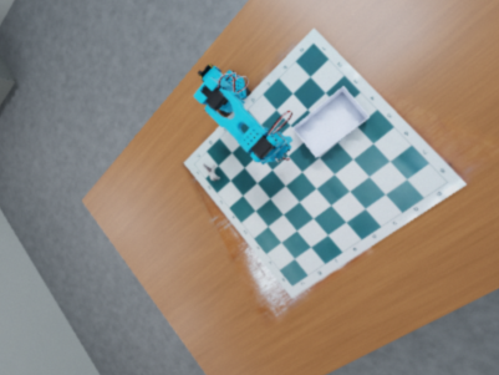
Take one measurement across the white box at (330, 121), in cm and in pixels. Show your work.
Physical span ≈ 9.9 cm
Edge pixels: (318, 107), (343, 137)
Span in pixels = √((343 - 318)² + (137 - 107)²) = 39 px
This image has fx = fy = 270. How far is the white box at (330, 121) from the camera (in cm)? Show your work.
Depth = focal length · physical span / span in pixels = 270 · 9.9 / 39 = 68.5 cm
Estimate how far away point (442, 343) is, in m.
1.301
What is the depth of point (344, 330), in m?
0.728
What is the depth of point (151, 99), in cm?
169.6
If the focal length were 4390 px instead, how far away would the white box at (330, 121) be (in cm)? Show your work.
Depth = focal length · physical span / span in pixels = 4390 · 9.9 / 39 = 1114.4 cm
